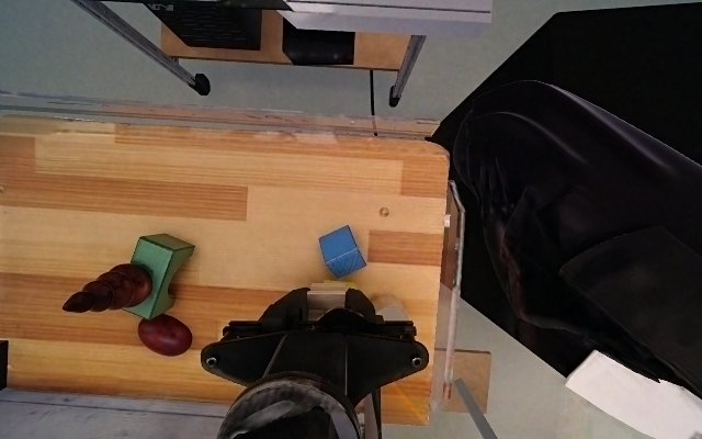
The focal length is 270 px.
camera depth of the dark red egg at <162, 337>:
228 mm.
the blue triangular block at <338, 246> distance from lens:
222 mm.
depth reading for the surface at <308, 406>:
74 mm.
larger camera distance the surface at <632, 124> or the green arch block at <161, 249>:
The surface at <632, 124>.
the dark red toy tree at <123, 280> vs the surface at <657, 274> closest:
The dark red toy tree at <123, 280>.
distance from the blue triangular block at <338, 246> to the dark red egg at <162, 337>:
167 mm.
